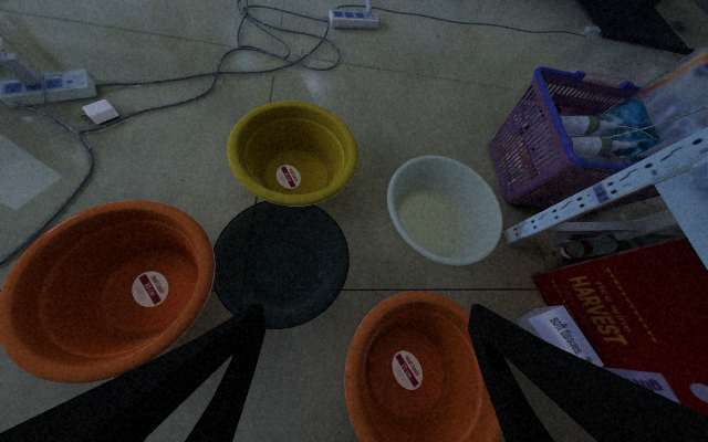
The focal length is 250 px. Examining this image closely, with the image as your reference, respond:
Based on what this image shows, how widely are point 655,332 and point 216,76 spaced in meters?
1.22

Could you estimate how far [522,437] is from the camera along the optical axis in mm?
77

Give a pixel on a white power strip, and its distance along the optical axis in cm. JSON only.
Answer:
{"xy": [81, 87], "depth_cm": 65.5}

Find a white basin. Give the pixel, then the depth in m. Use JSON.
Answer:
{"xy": [456, 216], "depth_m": 0.726}

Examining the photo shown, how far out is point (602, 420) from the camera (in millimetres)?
50

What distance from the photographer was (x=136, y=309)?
50.4cm

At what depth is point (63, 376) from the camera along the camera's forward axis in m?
0.36

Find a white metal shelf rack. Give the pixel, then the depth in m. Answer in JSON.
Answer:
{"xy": [660, 166], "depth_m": 0.414}

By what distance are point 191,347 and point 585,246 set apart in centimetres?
94.2

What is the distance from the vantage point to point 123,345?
0.45 m

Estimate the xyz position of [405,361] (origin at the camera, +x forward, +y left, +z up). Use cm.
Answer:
(55.1, -11.2, -30.7)

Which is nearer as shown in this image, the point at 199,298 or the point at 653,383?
the point at 199,298

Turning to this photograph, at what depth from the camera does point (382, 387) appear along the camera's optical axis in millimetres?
525

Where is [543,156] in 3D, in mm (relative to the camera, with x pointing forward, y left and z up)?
(642, -481, 164)

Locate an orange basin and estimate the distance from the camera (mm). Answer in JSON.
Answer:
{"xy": [115, 306], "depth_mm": 500}

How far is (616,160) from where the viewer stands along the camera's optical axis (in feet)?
2.31

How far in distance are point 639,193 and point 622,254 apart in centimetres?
36.1

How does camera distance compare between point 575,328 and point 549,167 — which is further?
point 549,167

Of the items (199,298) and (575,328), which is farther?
(575,328)

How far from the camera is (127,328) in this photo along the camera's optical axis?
1.607ft

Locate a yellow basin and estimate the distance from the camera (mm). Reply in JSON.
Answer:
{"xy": [272, 139], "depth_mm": 680}

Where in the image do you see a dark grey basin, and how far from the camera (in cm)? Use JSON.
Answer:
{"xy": [278, 260], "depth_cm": 59.2}

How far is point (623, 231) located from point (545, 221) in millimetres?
335
